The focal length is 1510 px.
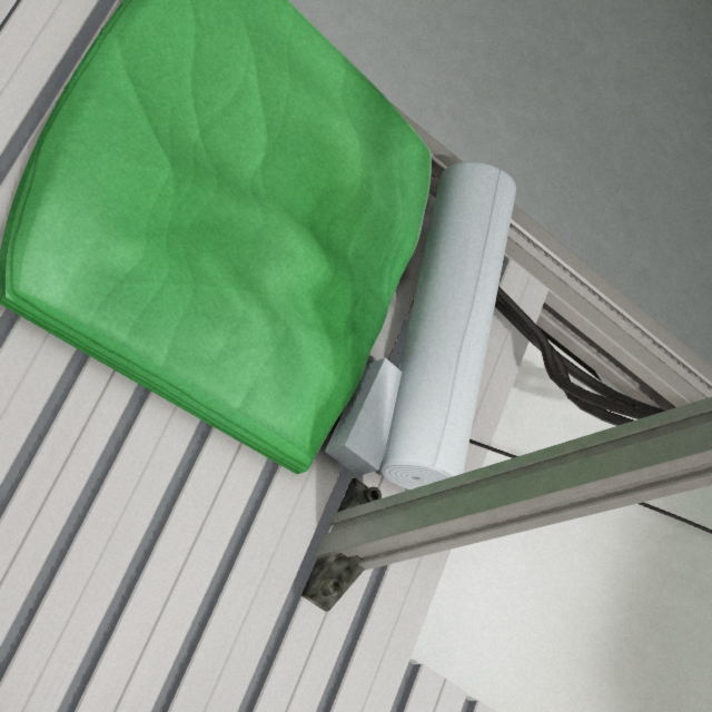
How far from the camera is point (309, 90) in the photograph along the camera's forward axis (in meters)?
0.886

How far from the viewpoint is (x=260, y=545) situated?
83.9 centimetres

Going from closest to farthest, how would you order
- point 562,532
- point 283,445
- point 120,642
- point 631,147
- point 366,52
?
1. point 120,642
2. point 283,445
3. point 562,532
4. point 366,52
5. point 631,147

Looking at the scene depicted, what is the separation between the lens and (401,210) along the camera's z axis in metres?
0.899

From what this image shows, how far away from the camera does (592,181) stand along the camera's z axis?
2162 millimetres

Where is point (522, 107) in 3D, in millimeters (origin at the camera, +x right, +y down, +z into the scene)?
(233, -348, 2120)

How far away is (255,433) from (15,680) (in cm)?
18.5

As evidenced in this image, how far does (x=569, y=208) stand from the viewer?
212.3 cm

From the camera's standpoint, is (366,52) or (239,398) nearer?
(239,398)

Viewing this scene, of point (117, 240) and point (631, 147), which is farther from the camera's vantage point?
point (631, 147)

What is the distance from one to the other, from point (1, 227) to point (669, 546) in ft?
1.740

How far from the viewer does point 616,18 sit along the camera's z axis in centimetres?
227.7

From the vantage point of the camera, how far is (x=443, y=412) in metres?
0.871

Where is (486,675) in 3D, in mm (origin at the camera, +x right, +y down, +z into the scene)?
(82, 202, 954)

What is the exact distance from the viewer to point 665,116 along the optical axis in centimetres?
228.6

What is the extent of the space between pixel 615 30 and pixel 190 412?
1.602 meters

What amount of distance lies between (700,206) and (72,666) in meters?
1.699
